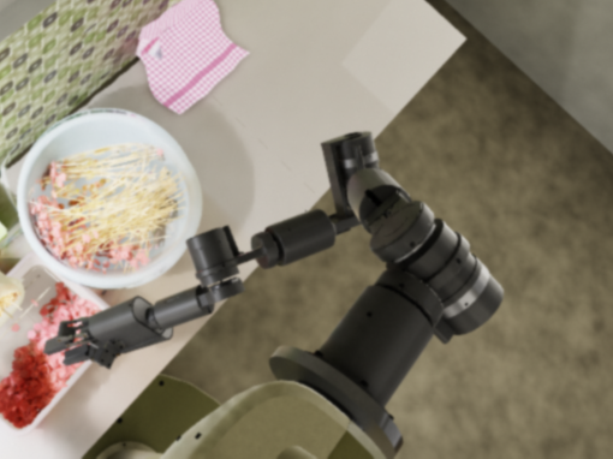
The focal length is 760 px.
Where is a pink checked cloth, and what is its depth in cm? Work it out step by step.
Pixel: (197, 37)
Opposite edges: (166, 11), (216, 82)
Apparent size = √((216 - 166)² + (82 - 11)²) = 87 px
Real size ≈ 19.6 cm
Distance from the camera = focal length · real size / apparent size = 760 · 19.6 / 87 = 171.2 cm
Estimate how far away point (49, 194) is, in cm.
152.0
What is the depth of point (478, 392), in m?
2.43
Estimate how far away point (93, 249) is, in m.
1.45
